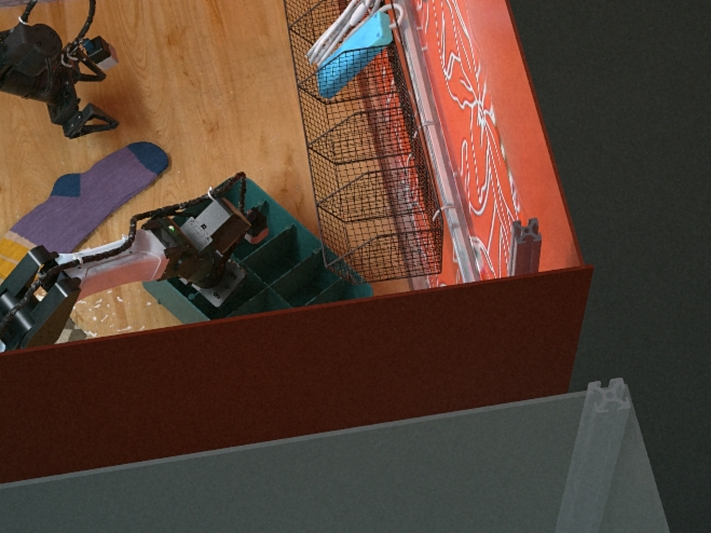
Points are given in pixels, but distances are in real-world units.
line length the point at (115, 152) to the point at (256, 296): 0.39 meters
depth reading for the point at (244, 244): 4.52 meters
the point at (227, 298) distance to camera: 4.32 meters
